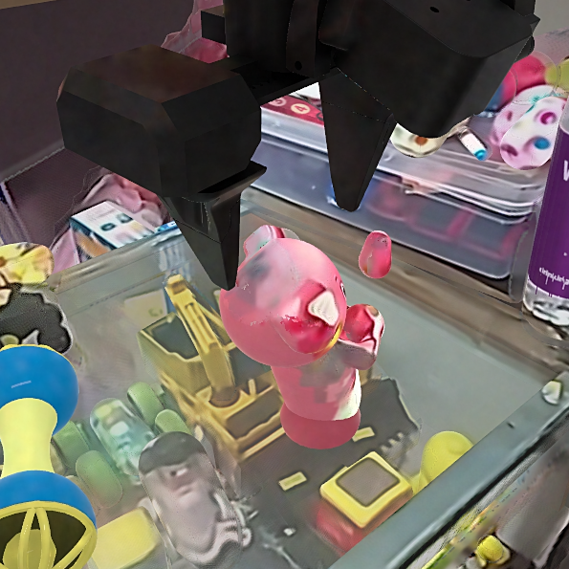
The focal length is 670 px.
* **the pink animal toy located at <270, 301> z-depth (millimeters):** 346
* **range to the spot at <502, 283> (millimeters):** 518
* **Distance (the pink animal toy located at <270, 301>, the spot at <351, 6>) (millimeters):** 166
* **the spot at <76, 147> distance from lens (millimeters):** 227
